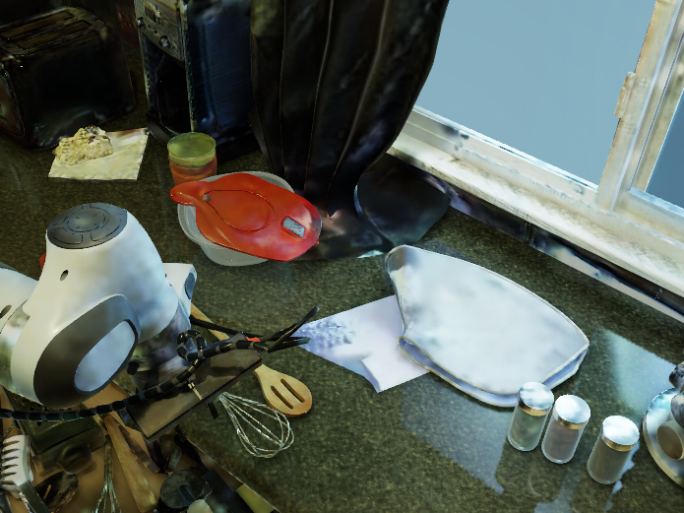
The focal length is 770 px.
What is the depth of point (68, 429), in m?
1.122
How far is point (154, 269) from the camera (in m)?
0.722
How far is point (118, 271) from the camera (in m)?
0.682
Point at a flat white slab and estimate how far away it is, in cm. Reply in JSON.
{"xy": [474, 325], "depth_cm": 115.2}
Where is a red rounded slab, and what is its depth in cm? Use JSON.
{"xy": [263, 208], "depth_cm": 120.1}
